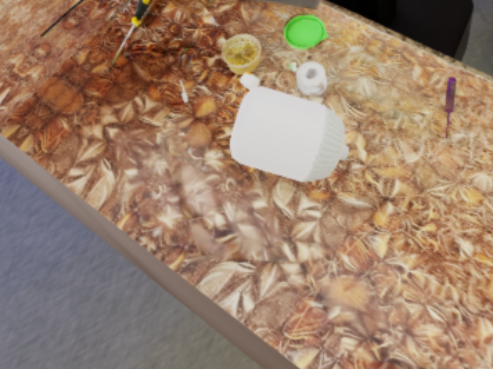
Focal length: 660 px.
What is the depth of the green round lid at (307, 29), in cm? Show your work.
Real size ≈ 7.6 cm
Edges: (285, 40), (322, 22)
Size in the image = sqrt((322 - 285)^2 + (40 - 22)^2) = 41 px
Distance from the camera = focal length * real size / size in the image = 660 * 7.6 / 41 = 122.3 cm
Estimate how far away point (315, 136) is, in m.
0.986
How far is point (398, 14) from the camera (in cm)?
210.9
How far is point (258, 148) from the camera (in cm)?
99.1
